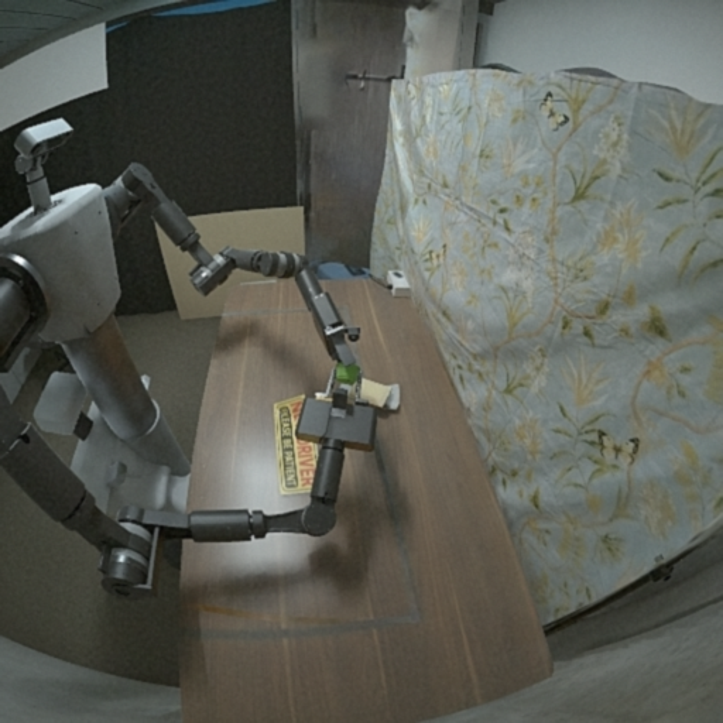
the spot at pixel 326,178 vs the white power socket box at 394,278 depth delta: 73 cm.
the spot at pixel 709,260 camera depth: 27 cm.
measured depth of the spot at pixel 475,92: 65 cm.
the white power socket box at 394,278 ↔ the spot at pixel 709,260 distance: 119 cm.
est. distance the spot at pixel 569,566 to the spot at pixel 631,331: 46 cm.
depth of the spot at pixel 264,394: 98 cm.
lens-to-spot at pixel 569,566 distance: 53 cm.
